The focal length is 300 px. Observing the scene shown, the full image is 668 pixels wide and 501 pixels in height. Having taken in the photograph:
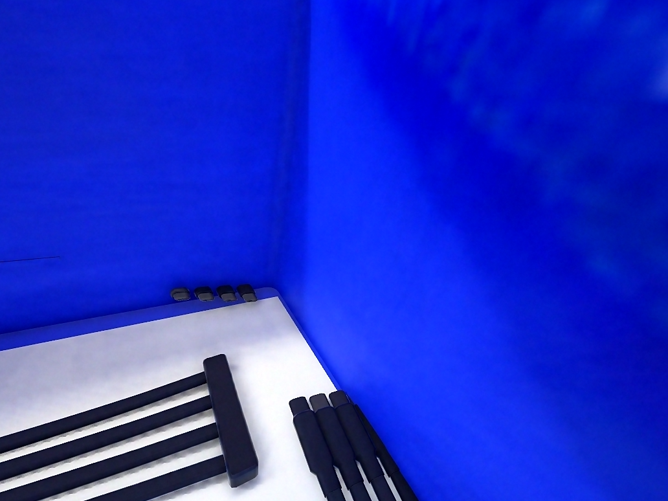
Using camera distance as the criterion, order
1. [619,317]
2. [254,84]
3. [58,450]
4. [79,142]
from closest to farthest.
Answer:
[619,317] < [58,450] < [79,142] < [254,84]

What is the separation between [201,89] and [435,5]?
3.85 inches

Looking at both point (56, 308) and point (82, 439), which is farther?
point (56, 308)

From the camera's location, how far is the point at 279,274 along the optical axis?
191mm

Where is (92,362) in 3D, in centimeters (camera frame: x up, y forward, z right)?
(-4.9, 12.7, -10.6)

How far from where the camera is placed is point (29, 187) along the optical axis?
11.4 centimetres

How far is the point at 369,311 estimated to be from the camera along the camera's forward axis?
4.57 inches

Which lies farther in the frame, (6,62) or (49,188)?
(49,188)

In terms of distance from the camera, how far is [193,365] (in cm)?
13.6

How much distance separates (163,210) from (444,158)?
129 millimetres

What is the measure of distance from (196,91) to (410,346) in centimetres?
13.5

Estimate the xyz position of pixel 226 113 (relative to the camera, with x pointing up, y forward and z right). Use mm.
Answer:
(64, 138, -50)

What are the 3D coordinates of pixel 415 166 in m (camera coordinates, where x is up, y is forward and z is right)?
(0.025, 0.091, 0.025)

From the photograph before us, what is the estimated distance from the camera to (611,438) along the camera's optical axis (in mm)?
58

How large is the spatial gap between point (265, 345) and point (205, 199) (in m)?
0.082

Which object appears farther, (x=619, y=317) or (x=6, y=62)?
(x=6, y=62)

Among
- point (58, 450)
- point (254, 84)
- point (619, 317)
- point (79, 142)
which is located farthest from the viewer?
point (254, 84)

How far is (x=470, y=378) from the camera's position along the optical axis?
0.082 metres

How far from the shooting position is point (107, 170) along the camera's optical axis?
0.408ft

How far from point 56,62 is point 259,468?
0.525 feet

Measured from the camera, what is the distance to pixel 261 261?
187 mm

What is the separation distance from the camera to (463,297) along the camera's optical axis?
81mm

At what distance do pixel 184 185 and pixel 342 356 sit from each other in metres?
0.111
